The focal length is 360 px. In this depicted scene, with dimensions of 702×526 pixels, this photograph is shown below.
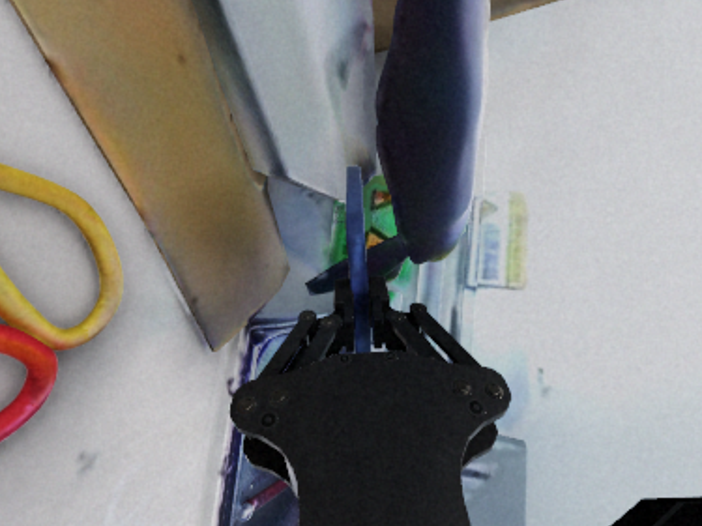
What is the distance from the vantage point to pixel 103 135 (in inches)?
6.82

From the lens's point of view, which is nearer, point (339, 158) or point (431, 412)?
point (431, 412)

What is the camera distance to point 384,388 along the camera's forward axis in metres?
0.121

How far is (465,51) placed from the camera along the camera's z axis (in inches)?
9.09

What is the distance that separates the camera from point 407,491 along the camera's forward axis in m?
0.097

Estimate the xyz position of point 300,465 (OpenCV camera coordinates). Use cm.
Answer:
(-1.3, 5.4, 10.3)

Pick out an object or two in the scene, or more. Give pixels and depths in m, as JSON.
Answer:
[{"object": "dark blue slab", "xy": [358, 277], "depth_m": 0.161}, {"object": "tan cardboard sheet", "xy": [135, 55], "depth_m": 0.183}]

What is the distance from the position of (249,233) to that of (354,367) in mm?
190

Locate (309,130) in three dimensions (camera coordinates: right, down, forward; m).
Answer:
(-0.030, -0.103, 0.263)

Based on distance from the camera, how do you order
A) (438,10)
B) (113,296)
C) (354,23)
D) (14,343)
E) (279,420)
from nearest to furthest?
(279,420), (14,343), (113,296), (438,10), (354,23)

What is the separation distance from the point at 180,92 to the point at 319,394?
0.196 m

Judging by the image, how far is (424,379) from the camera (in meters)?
0.123

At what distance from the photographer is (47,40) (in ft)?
0.482

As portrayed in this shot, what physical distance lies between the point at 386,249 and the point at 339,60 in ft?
0.562

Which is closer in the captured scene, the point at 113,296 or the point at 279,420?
the point at 279,420

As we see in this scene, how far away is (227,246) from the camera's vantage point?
10.41 inches

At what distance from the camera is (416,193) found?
27.1 cm

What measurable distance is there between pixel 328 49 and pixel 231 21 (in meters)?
0.075
